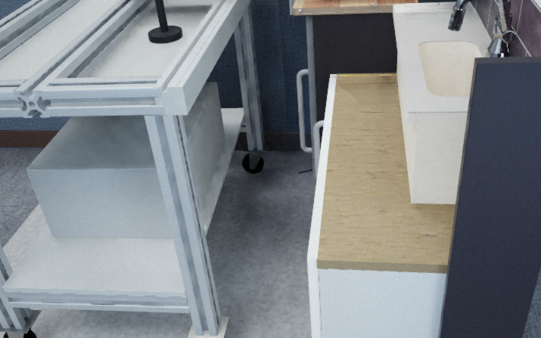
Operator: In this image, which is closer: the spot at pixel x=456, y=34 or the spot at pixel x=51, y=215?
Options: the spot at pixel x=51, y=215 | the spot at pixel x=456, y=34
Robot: the spot at pixel x=456, y=34
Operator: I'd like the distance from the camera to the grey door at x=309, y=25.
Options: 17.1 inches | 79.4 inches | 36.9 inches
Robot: 36.9 inches
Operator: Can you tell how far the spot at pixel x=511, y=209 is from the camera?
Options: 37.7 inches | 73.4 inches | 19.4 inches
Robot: 19.4 inches
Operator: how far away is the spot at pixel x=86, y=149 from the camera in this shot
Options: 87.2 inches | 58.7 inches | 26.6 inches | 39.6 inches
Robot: 39.6 inches
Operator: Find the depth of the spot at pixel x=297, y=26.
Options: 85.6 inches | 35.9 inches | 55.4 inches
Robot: 55.4 inches
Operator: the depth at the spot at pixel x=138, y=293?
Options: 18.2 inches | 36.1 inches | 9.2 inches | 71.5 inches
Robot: 36.1 inches
